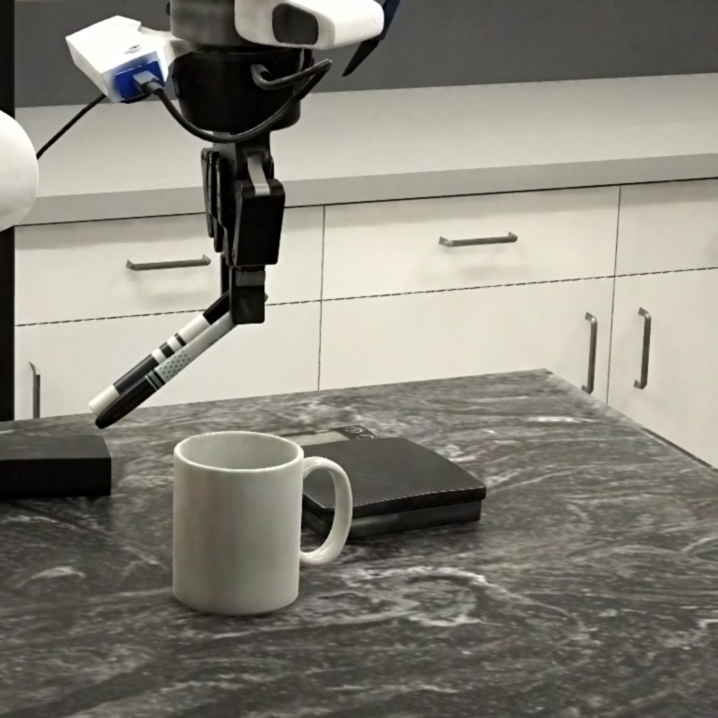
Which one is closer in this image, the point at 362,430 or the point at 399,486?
the point at 399,486

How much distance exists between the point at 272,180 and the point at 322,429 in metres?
0.377

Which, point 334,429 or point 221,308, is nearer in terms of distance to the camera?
point 221,308

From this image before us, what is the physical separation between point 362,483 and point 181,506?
20.4 centimetres

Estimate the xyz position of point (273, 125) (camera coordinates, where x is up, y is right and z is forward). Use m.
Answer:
(0.144, -0.053, 1.747)

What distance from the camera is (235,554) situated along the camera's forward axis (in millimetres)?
1746

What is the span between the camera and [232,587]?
5.749 ft

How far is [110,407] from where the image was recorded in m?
1.794

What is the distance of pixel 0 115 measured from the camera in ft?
7.266

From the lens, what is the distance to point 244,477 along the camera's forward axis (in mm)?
1732

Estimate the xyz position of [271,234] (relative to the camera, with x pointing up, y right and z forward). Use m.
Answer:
(0.077, -0.054, 1.745)

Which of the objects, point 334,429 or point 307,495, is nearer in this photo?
point 307,495

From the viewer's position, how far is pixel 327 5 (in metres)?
1.708

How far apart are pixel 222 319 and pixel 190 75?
0.161 m

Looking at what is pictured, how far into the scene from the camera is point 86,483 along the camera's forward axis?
1.965m

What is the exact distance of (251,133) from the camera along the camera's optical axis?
1.692 m

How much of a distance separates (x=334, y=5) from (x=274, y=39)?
0.042m

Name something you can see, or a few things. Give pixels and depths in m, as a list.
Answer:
- black rectangular block (46,478): 1.957 m
- white marker (209,334): 1.797 m
- white cup (238,542): 1.744 m
